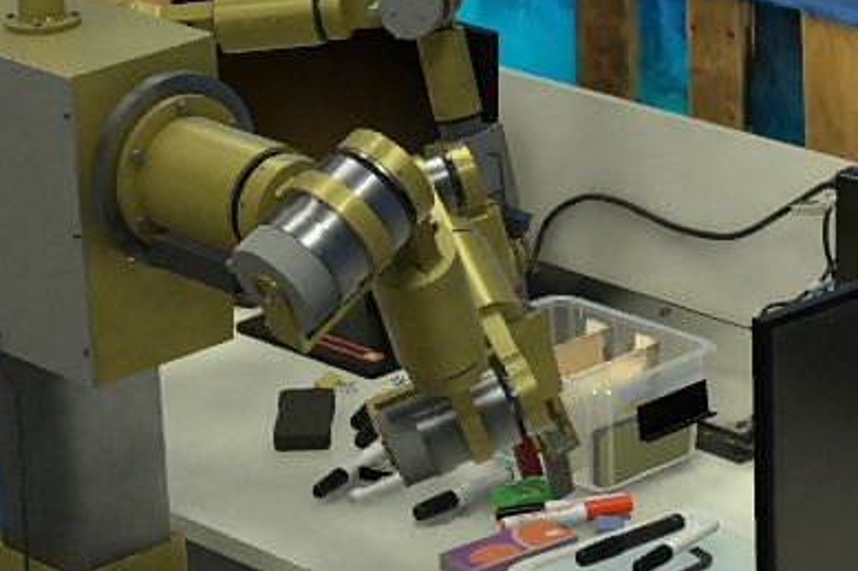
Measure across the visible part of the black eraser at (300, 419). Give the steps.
True size ≈ 5.9 cm
Endpoints: (275, 419), (332, 419)
Size in pixels = 332 - 275 = 57 px
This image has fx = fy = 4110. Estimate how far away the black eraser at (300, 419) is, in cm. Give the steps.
Distance from the camera = focal length · true size / size in pixels = 4110 · 5.9 / 57 = 425.4 cm
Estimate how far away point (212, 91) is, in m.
3.61
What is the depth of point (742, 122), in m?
4.23
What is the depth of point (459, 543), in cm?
400.9
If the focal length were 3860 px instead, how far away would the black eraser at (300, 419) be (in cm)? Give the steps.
Distance from the camera = focal length · true size / size in pixels = 3860 · 5.9 / 57 = 399.5 cm
